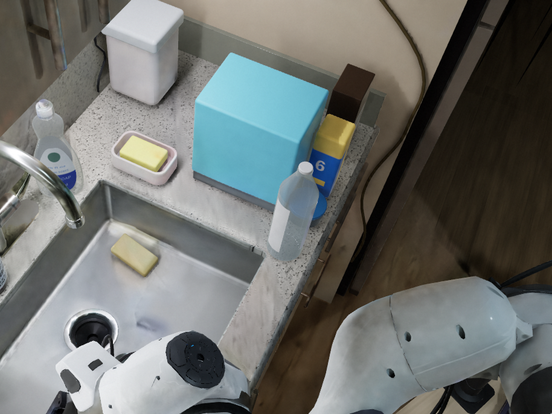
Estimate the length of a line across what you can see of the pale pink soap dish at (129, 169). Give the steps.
Real size ≈ 14.0 cm
Opposite edges: (114, 144), (173, 170)
Apparent size = √((173 - 114)² + (170 - 144)²) = 64 px
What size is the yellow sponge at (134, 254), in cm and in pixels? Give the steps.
Real size ≈ 10.6 cm
Opposite edges: (116, 241), (152, 268)
Apparent size = √((152 - 116)² + (268 - 241)²) = 45 px
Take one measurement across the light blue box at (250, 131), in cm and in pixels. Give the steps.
Real size ≈ 27.9 cm
Opposite edges: (227, 193), (275, 69)
Apparent size = √((275 - 227)² + (193 - 69)²) = 133 px
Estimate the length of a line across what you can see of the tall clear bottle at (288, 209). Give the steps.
Real size ≈ 7.3 cm
Opposite edges: (274, 206), (312, 215)
Apparent size = √((312 - 274)² + (215 - 206)²) = 39 px
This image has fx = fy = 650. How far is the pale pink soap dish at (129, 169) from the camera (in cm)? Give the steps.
Distance from the camera = focal length × real size / apparent size = 650 × 14.0 / 64 = 142.2 cm
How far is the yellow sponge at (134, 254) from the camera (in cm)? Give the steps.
Distance from the camera = focal length × real size / apparent size = 650 × 10.6 / 45 = 153.1 cm
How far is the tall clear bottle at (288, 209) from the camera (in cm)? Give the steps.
Distance from the camera = focal length × real size / apparent size = 650 × 7.3 / 39 = 121.7 cm
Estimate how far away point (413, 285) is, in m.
2.33
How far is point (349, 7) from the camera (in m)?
1.36
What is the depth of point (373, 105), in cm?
151.1
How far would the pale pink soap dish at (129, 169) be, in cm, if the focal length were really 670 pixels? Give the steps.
Distance from the camera = focal length × real size / apparent size = 670 × 14.0 / 64 = 146.6 cm
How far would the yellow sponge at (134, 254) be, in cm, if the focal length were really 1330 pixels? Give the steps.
Distance from the camera = focal length × real size / apparent size = 1330 × 10.6 / 45 = 313.3 cm
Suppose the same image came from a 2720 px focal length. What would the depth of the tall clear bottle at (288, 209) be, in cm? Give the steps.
Distance from the camera = focal length × real size / apparent size = 2720 × 7.3 / 39 = 509.1 cm
